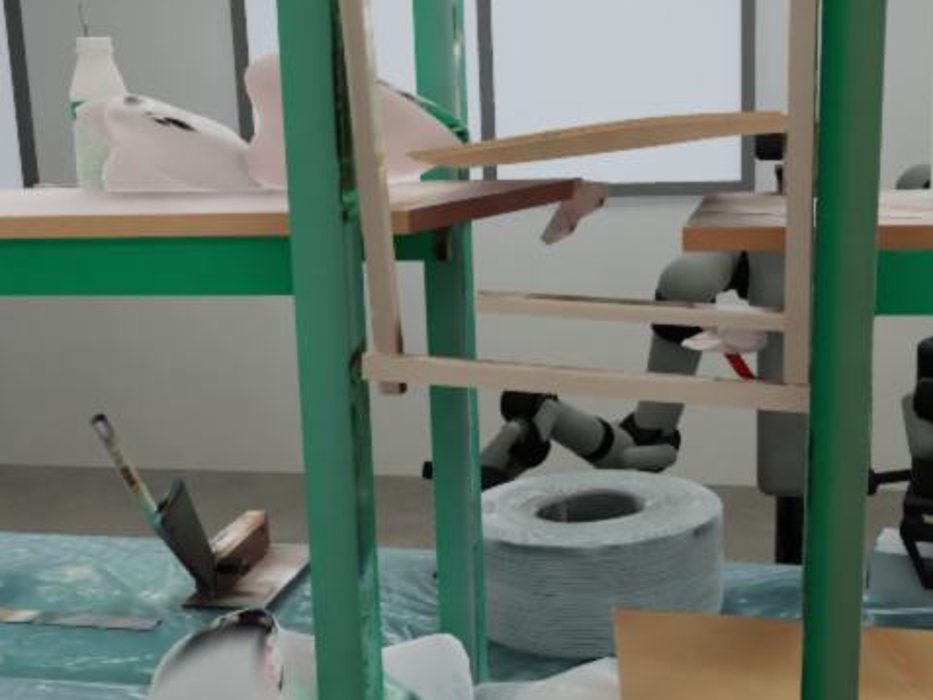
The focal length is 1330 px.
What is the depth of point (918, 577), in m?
1.512
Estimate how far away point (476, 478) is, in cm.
133.0
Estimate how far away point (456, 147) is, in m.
0.921
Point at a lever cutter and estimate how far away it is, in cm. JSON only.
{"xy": [265, 568], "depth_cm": 178.2}
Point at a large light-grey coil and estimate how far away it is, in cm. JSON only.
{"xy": [593, 564], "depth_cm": 144.6}
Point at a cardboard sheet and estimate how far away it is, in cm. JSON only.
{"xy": [583, 135], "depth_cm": 92.9}
